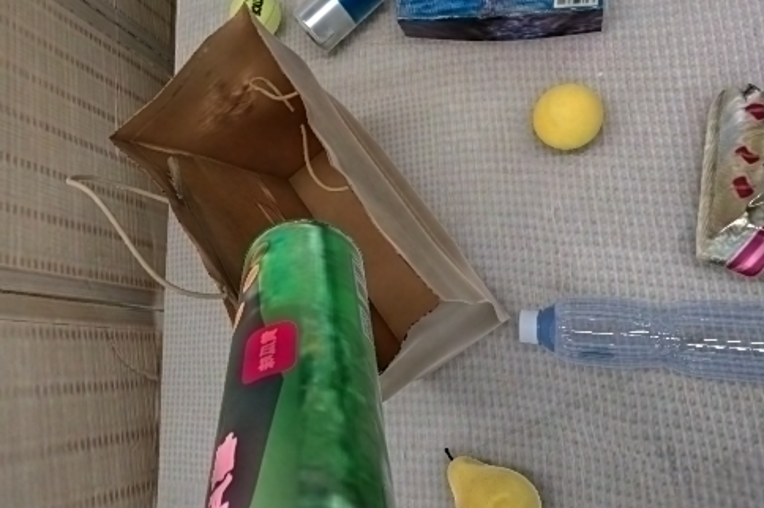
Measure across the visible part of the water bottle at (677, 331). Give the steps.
True size ≈ 5.8 cm
Endpoints: (676, 370), (679, 301)
Size in the image = √((679 − 676)² + (370 − 301)²) = 69 px
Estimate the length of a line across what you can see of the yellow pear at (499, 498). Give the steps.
True size ≈ 7.1 cm
Endpoints: (456, 507), (536, 491)
Size in the image = √((536 − 456)² + (507 − 491)²) = 82 px
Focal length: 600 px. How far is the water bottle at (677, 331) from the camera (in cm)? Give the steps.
Depth = focal length × true size / size in the image = 600 × 5.8 / 69 = 50.4 cm
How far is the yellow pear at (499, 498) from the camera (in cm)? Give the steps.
Depth = focal length × true size / size in the image = 600 × 7.1 / 82 = 52.0 cm
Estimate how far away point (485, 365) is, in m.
0.599
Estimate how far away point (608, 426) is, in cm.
54.6
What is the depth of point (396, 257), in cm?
65.7
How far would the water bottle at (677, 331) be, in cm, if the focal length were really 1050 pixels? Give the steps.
Depth = focal length × true size / size in the image = 1050 × 5.8 / 69 = 88.3 cm
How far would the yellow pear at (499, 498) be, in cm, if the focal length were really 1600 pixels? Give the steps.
Depth = focal length × true size / size in the image = 1600 × 7.1 / 82 = 138.5 cm
